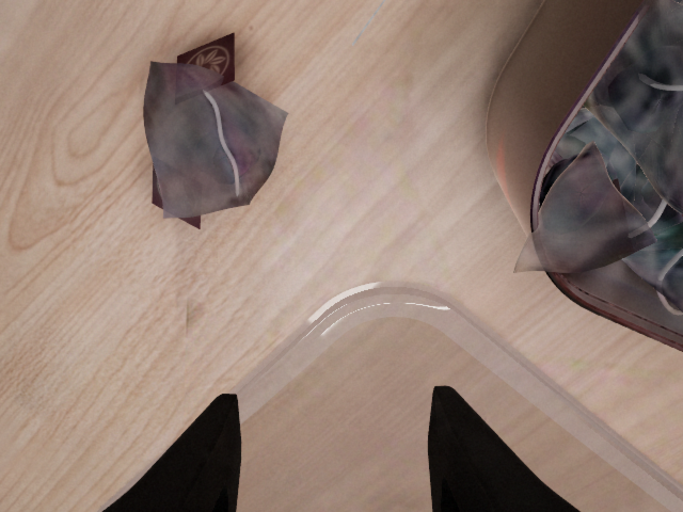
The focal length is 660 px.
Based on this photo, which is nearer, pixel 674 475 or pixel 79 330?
pixel 79 330

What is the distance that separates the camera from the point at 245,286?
0.268m

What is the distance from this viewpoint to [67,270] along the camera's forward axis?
26.5 centimetres

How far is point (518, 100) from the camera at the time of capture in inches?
7.70

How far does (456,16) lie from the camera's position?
212mm

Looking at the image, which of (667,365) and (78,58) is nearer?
(78,58)

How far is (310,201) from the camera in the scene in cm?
24.7

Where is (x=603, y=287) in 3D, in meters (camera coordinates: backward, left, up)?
(-0.209, -0.082, -0.010)

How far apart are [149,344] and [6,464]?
11.1 cm

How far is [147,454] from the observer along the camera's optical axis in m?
0.320

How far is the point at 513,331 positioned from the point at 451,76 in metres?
0.113

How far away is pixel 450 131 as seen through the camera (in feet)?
0.763

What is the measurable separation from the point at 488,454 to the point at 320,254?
179 millimetres

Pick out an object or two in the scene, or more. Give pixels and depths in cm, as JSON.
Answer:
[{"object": "mesh tea bag", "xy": [211, 147], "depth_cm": 21.1}, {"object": "brown tea box", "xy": [571, 58], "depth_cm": 17.2}]

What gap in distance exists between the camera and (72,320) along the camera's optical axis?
0.911ft

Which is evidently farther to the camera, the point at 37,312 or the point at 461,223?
the point at 37,312

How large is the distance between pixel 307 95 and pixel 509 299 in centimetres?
11.6

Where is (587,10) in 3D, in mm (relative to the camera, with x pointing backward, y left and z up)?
(-174, -64, 64)
